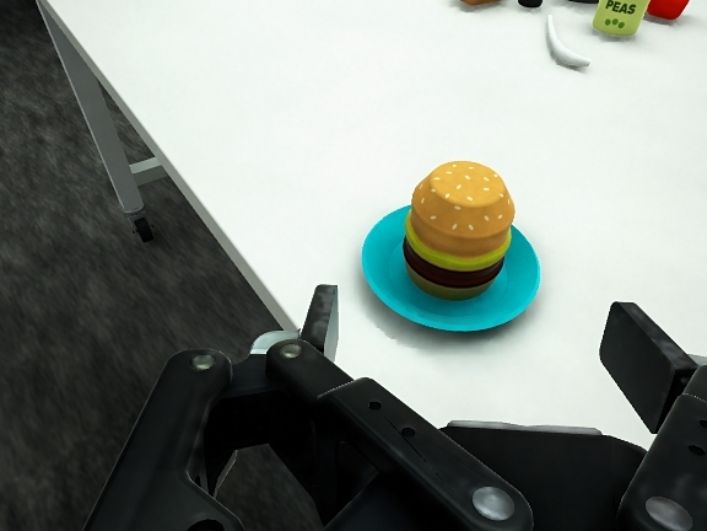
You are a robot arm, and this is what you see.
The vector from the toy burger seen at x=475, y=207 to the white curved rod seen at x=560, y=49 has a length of 329 mm.
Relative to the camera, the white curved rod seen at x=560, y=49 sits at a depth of 460 mm.
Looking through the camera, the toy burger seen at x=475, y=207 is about 219 mm away.
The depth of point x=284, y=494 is 971 mm.
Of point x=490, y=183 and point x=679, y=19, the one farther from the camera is point x=679, y=19.
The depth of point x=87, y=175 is 1660 mm.
